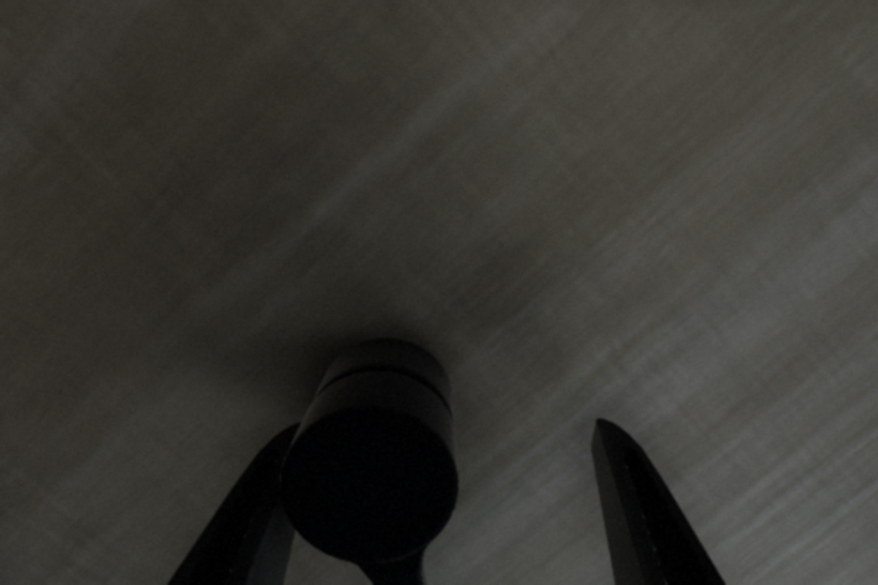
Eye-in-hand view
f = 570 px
The left/right gap between the gripper fingers and the spot at (875, 94) measures 8.9 cm right.
The left/right displacement of the spot at (258, 92) relative to the tool tip is 3.8 cm left.
The horizontal offset in the image from the tool tip to the spot at (758, 40) is 6.2 cm right.
Seen from the camera, the spot at (875, 94) lies at a depth of 12.0 cm.
The spot at (758, 40) lies ahead of the gripper tips, along the gripper axis, by 4.4 cm.
